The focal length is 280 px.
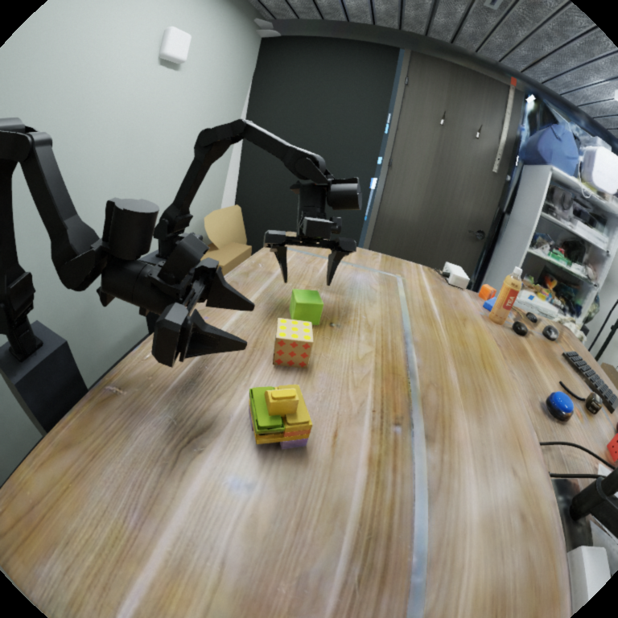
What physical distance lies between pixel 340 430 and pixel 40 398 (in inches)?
20.79

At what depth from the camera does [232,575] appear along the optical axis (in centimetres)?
17.0

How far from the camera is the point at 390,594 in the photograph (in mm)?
164

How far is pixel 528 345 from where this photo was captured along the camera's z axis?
0.717 metres

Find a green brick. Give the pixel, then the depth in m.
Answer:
(258, 393), 0.318 m

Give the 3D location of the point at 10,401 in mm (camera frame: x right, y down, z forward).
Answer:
(-1189, 368, 604)

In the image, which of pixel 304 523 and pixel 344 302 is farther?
pixel 344 302

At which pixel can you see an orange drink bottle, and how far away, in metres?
(501, 313), 0.787 metres

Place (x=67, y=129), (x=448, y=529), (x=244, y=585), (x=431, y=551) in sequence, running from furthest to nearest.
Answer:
1. (x=67, y=129)
2. (x=448, y=529)
3. (x=431, y=551)
4. (x=244, y=585)

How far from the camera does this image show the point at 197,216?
177.0cm

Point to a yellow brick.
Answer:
(276, 401)

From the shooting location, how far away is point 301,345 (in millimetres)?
422

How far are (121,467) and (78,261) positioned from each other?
0.248 meters

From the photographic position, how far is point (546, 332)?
2.581ft

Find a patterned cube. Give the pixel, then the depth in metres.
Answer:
[292, 332], 0.431 metres

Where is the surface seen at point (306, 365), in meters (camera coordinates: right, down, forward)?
(-0.003, 0.092, 0.444)

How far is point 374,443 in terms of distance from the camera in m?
0.338

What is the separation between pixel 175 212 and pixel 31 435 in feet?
3.932

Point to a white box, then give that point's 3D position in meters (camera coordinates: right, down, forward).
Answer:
[461, 282], at (0.547, -0.097, 0.895)

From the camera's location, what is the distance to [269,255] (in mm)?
854

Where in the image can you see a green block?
(308, 302)

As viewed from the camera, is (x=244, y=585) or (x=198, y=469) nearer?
(x=244, y=585)

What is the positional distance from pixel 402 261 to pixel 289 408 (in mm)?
896
